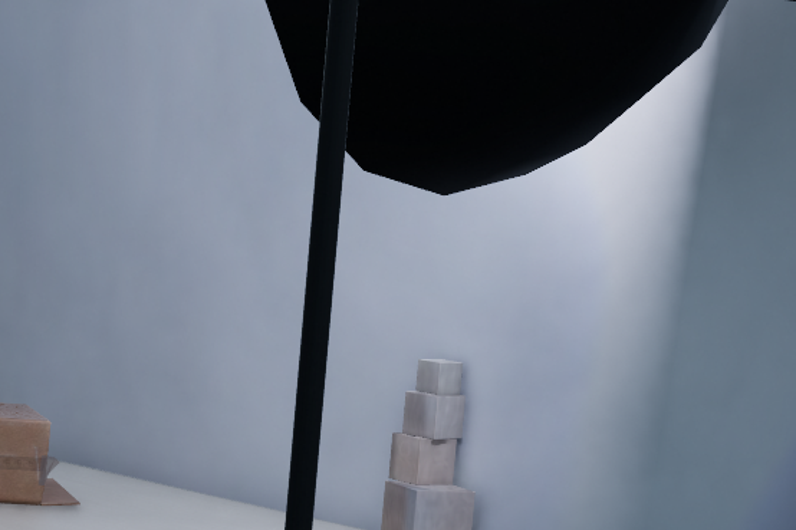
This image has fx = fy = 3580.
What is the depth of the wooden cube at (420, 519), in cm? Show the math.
Physical size: about 10.9 cm
Opposite edges: (382, 516), (472, 524)
Apparent size = sqrt((472 - 382)^2 + (524 - 516)^2) = 90 px
Distance from the camera = focal length * physical size / apparent size = 3580 * 10.9 / 90 = 433.6 cm
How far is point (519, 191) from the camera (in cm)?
419.6
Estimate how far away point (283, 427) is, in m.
4.491
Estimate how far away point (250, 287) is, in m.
4.531
